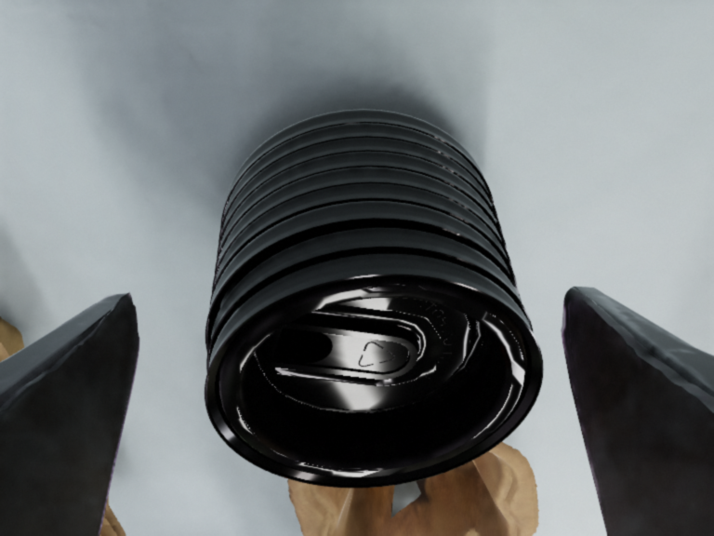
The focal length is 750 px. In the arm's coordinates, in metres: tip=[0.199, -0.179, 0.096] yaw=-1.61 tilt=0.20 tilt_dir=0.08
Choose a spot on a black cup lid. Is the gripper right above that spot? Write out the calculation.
Black cup lid: pixel (429, 392)
Where the gripper would land: (350, 28)
Error right in the image ≈ 0.023 m
Error up in the image ≈ -0.085 m
Image right, in the arm's axes = (cos(yaw), sin(yaw)) = (cos(-1.61), sin(-1.61)) = (-0.039, -0.999)
Image up, in the arm's axes = (-sin(yaw), cos(yaw)) = (0.999, -0.039)
Move = error right · image right + error up · image up = 0.023 · (-0.039, -0.999) + (-0.085) · (0.999, -0.039) = (-0.086, -0.020) m
Goal = tip + move = (0.199, -0.179) + (-0.086, -0.020) = (0.113, -0.199) m
Distance to move = √((-0.086)² + (-0.020)²) = 0.088 m
Lined up (within 0.02 m)? 0.088 ≥ 0.02, so no
